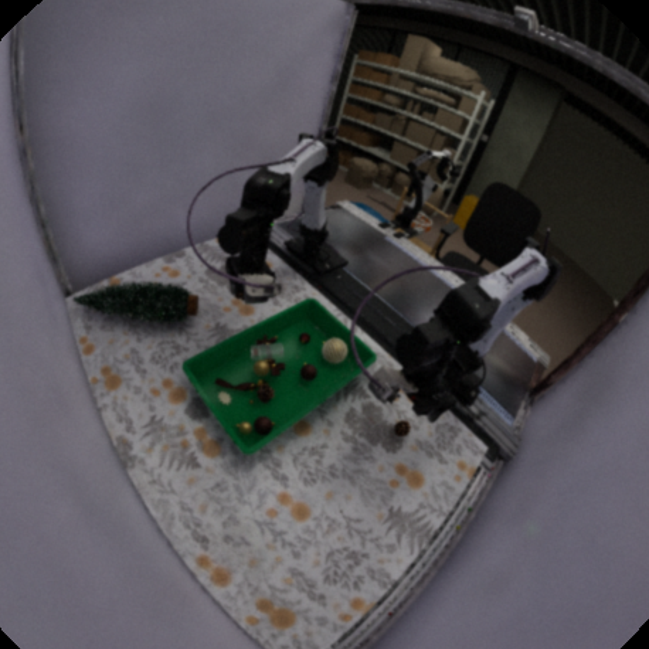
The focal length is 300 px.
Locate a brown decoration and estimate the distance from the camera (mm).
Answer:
(268, 390), 619 mm

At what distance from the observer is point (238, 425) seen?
568 mm

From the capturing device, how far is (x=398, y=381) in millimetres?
488

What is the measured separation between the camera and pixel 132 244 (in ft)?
2.664

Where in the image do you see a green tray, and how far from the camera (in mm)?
[220,360], 665 mm

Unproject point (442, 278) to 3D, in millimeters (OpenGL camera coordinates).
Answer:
(497, 196, -1184)

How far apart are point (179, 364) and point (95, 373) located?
0.727ft

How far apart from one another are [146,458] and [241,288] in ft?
1.310

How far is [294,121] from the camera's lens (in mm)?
922

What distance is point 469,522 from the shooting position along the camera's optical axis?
56.1 cm

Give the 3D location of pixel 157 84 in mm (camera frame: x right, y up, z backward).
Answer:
(-433, 640, -523)

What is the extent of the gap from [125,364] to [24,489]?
1.833 ft

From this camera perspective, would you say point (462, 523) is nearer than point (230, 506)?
No

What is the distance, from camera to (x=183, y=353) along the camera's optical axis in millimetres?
670

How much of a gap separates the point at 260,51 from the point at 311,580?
132.8 cm

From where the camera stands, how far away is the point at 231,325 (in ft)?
2.507

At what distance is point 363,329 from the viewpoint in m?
0.884

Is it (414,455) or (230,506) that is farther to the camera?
(414,455)

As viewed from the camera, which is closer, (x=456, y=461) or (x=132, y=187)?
(x=456, y=461)
